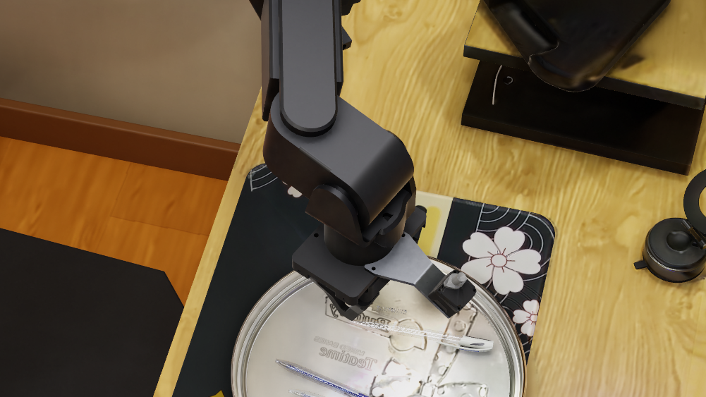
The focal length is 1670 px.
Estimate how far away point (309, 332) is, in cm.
149.4
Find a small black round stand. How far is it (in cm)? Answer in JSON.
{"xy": [673, 256], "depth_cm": 149.6}
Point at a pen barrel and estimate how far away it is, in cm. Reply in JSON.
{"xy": [369, 323], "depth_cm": 148.5}
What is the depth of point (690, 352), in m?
1.47
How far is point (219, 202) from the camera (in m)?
2.50
